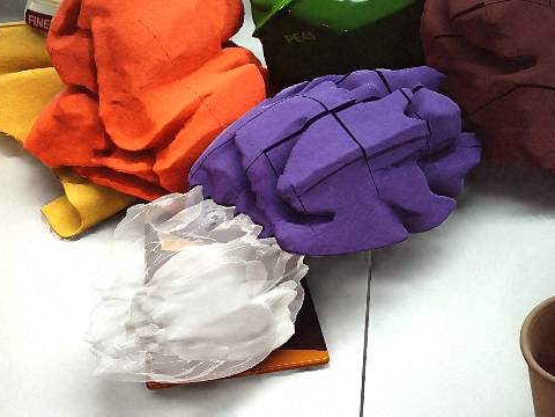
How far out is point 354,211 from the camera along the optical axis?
4.684 feet

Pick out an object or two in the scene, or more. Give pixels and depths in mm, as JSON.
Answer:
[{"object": "crumpled translucent packaging", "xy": [179, 308], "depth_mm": 1384}, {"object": "purple cloth", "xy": [368, 139], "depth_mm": 1430}]

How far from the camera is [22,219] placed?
60.85 inches

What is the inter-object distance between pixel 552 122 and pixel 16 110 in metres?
0.40

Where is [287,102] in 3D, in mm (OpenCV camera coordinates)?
(7, -72, 1460)

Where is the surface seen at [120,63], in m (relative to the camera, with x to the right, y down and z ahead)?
(-0.110, -0.102, 1.498)

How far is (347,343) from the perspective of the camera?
144.6 centimetres

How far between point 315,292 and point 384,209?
0.271 ft

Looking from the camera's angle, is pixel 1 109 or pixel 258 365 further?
pixel 1 109

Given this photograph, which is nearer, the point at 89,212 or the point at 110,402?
the point at 110,402

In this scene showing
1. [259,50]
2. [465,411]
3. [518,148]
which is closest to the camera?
[465,411]

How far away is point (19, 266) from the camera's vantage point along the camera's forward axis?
1515 millimetres

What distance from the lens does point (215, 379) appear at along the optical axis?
4.691 feet

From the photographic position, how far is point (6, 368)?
4.770ft

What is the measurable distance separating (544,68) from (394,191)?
14.3 cm

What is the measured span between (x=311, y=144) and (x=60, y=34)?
21.8 centimetres

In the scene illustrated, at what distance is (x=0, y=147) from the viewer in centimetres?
159.6

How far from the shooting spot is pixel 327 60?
60.14 inches
